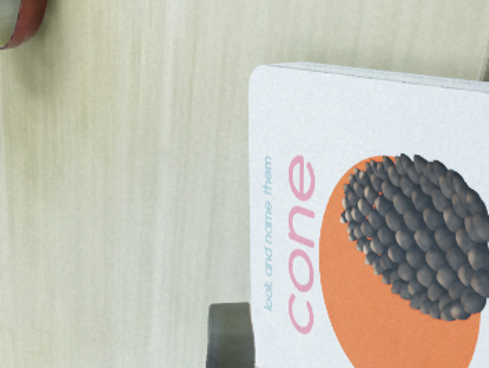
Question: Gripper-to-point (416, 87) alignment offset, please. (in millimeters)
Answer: 6 right / 40 up

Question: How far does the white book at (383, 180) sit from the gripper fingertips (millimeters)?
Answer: 51

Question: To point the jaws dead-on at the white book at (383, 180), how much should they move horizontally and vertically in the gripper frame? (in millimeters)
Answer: 2 right / 18 up

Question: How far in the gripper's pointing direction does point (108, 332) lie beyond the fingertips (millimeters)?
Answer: 235

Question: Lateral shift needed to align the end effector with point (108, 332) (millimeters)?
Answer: 91 left

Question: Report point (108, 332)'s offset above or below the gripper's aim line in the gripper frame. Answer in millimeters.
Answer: 108 down

